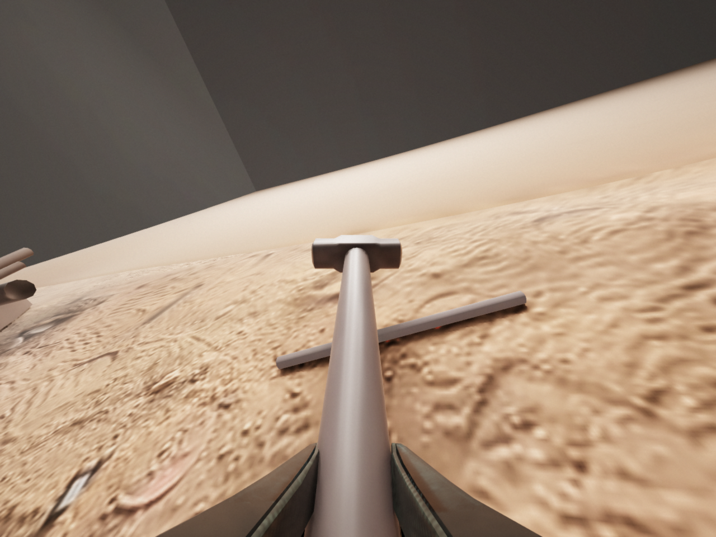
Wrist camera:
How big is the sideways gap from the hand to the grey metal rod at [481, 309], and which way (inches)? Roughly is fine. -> right 4
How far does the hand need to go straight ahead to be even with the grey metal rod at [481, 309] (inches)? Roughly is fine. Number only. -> 4
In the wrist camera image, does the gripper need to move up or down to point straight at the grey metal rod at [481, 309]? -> up
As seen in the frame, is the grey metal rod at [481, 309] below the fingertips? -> no
